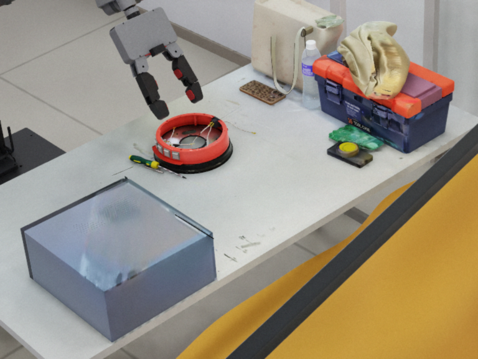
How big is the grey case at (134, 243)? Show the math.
Actual size ≈ 40.0 cm
Edge pixels: (51, 294), (184, 214)
Size in pixels = √((184 - 51)² + (294 - 214)²) = 155 px
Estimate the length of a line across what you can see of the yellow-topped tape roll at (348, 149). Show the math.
Actual size ≈ 6.7 cm
Edge pixels: (336, 149), (359, 149)
Size in pixels = 359 - 336 = 23 px
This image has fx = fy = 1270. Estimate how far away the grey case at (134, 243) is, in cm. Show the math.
Depth = focal length × actual size / size in pixels = 1270 × 40.0 / 155 = 327.7 cm
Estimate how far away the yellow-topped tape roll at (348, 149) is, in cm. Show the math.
Depth = focal length × actual size / size in pixels = 1270 × 6.7 / 23 = 370.0 cm
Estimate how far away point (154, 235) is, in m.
3.225
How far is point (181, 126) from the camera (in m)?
3.887
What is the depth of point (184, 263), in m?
3.201
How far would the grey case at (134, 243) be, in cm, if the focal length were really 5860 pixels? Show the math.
Depth = focal length × actual size / size in pixels = 5860 × 40.0 / 155 = 1512.3 cm
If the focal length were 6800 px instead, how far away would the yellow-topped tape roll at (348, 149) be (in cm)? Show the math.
Depth = focal length × actual size / size in pixels = 6800 × 6.7 / 23 = 1980.9 cm
